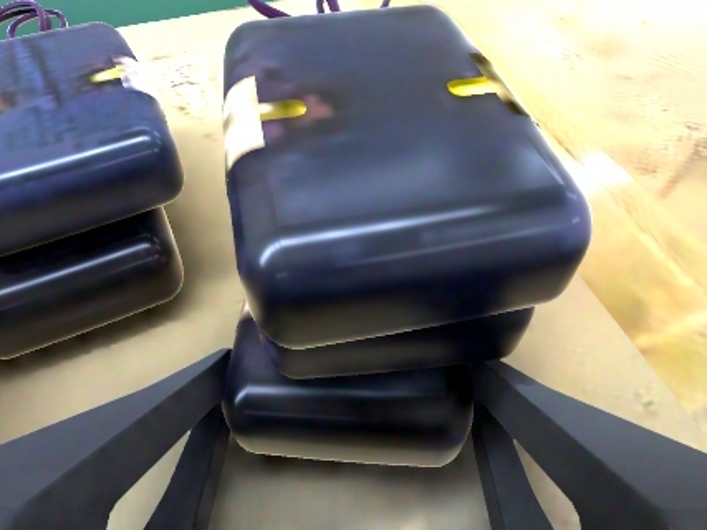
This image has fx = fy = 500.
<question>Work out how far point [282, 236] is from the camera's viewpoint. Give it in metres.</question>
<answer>approx. 0.072 metres</answer>
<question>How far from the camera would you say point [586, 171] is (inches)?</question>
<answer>approx. 7.8 inches</answer>
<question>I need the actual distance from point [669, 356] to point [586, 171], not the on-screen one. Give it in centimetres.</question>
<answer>approx. 8.3 centimetres</answer>
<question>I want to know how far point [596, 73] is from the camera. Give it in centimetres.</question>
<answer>approx. 24.5 centimetres</answer>
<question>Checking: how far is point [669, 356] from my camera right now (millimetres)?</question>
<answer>approx. 144 millimetres</answer>
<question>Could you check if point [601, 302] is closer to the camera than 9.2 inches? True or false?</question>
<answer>true</answer>
